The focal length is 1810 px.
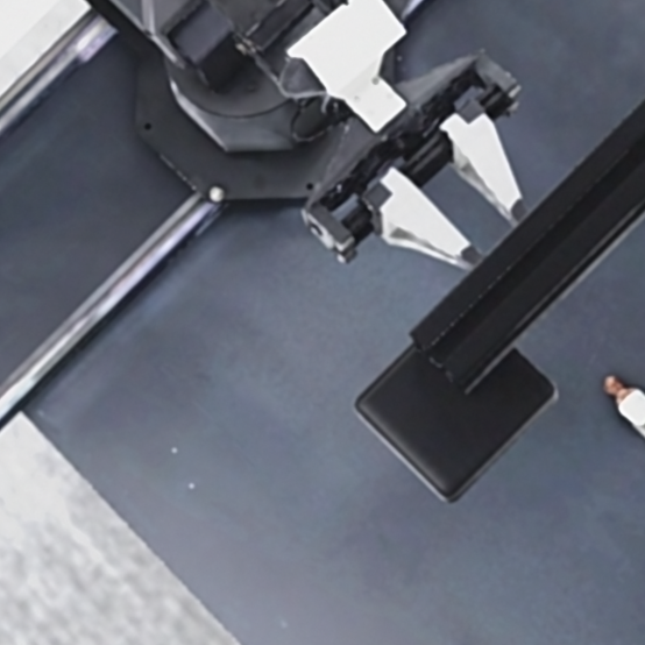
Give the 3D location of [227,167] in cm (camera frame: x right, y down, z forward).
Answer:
(-7.4, -12.0, 140.3)

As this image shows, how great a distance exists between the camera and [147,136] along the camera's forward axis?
4.661 ft

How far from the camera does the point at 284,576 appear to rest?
1.348 m

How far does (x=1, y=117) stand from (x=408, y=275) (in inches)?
14.19

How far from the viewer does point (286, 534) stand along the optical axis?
1356mm

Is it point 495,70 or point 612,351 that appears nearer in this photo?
point 495,70

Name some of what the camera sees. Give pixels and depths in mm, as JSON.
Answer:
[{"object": "candy", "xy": [632, 410], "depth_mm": 1317}]

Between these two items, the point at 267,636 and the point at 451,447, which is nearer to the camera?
the point at 451,447

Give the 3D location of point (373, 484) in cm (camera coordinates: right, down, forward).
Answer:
(3.8, 12.2, 135.3)

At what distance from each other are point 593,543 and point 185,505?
0.308 metres

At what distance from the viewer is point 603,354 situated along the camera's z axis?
1346mm

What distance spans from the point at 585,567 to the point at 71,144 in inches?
20.95

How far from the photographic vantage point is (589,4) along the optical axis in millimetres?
1415

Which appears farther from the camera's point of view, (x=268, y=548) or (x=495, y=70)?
(x=268, y=548)

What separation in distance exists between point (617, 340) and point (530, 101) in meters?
0.202

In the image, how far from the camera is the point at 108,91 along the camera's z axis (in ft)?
4.830

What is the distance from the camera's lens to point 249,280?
4.628 feet

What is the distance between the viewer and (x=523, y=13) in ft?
4.668
